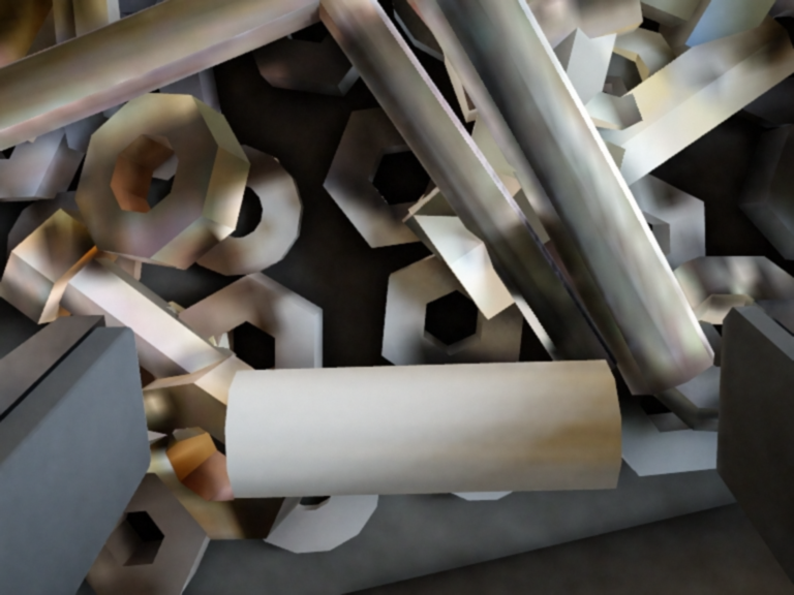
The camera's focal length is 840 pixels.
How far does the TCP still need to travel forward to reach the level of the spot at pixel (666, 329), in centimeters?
1.1 centimeters
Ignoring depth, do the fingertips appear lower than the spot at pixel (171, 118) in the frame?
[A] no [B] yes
B
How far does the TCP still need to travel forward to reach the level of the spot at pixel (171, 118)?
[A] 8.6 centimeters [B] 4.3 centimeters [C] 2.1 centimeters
C
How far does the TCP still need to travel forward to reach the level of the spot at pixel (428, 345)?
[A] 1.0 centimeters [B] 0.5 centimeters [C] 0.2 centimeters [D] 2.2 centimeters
D
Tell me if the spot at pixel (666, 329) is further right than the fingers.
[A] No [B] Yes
B
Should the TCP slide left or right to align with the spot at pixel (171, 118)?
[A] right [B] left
B
